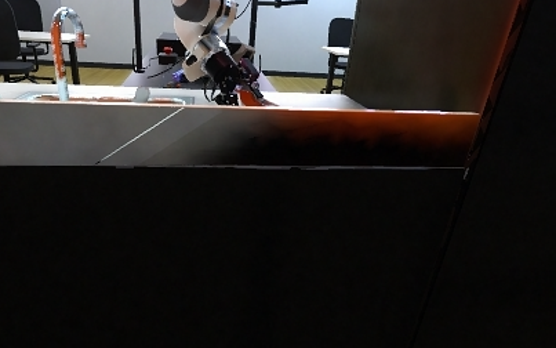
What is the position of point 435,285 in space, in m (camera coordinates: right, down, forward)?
(0.340, 0.244, 0.847)

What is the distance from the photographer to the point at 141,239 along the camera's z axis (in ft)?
2.065

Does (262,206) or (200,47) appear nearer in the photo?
(262,206)

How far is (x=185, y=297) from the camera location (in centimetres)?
71.2

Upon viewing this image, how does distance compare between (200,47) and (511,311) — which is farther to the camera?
(511,311)

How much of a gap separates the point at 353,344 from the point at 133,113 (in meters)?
0.734

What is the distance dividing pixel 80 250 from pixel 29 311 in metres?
0.181

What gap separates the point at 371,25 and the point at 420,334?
2.783 feet

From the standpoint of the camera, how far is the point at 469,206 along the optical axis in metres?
0.763

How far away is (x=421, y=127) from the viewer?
660 mm

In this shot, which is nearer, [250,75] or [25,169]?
[25,169]

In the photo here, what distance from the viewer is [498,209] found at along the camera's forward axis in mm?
783

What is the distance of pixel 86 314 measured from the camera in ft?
2.222

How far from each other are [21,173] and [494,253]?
3.149 ft

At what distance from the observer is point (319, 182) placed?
0.659 meters

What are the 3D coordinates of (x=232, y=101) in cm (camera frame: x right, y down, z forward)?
(-12.5, -18.8, 85.9)

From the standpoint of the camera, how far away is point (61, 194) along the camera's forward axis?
556 mm
